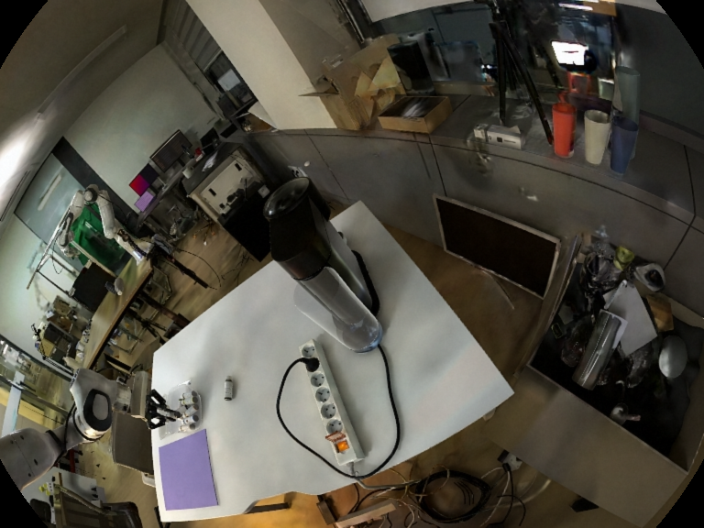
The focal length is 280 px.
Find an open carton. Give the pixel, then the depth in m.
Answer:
[358, 83], 1.160 m

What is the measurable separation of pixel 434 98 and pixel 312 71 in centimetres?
62.4

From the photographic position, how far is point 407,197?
1.478 meters

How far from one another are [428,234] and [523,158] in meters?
0.922

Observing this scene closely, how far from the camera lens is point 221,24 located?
109.0cm

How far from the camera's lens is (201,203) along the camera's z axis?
2.100 meters

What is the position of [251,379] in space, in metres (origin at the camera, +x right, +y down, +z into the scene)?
(-0.298, 0.342, 0.740)

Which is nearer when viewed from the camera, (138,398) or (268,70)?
(138,398)

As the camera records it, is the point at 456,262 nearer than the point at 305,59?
No

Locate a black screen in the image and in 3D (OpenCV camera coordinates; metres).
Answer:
(468, 225), at (0.529, -0.172, 1.173)

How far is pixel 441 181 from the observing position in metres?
1.156

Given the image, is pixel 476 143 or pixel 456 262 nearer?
pixel 476 143

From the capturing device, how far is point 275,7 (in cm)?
86.7

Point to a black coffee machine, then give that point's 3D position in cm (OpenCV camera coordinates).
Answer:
[313,246], at (-7.0, -3.2, 49.7)

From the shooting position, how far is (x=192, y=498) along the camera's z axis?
1.786 ft

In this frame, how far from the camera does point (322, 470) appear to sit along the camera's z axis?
502 mm

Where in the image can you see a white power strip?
[338,424]

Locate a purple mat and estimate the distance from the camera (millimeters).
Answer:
(175, 459), 656 millimeters

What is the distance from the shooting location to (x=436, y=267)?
157.1 cm

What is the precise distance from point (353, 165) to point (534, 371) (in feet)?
4.692

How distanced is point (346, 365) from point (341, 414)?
13.3 cm

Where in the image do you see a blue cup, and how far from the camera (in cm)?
[630, 128], 41.0 cm

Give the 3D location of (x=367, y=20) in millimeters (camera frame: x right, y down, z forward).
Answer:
(78, -1257, 1043)
